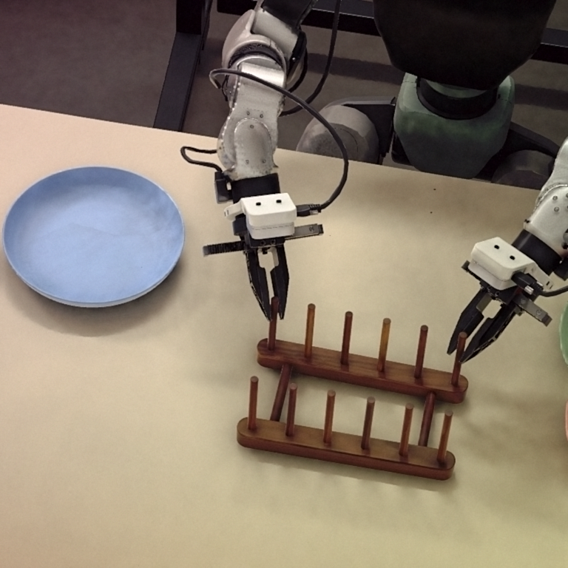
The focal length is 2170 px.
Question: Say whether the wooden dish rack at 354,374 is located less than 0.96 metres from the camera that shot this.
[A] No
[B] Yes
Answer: [A] No

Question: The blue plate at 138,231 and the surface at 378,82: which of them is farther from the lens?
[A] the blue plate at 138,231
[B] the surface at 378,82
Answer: [B] the surface at 378,82

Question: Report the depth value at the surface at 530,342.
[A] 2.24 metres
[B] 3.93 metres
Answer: [A] 2.24 metres

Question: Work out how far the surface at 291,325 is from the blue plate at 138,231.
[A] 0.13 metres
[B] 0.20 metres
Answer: [B] 0.20 metres

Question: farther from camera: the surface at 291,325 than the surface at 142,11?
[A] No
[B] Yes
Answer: [A] No

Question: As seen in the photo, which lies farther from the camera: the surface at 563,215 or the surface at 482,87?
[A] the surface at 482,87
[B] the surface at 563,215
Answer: [A] the surface at 482,87

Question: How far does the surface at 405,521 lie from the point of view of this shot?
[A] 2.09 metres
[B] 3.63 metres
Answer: [A] 2.09 metres

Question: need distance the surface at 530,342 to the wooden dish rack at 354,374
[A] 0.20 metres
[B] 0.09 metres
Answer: [A] 0.20 metres

